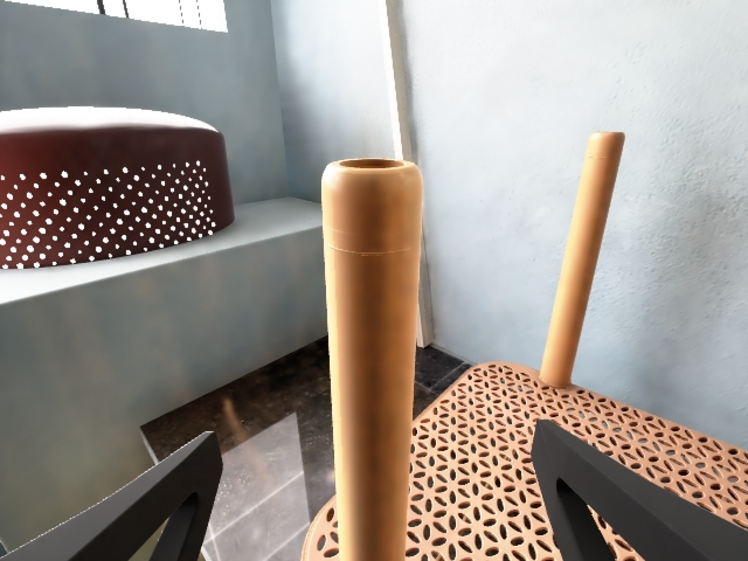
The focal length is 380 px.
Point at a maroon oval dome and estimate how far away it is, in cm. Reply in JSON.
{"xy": [153, 180], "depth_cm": 65.3}
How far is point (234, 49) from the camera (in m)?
0.951
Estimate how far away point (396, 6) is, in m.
0.720
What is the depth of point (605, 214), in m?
0.454
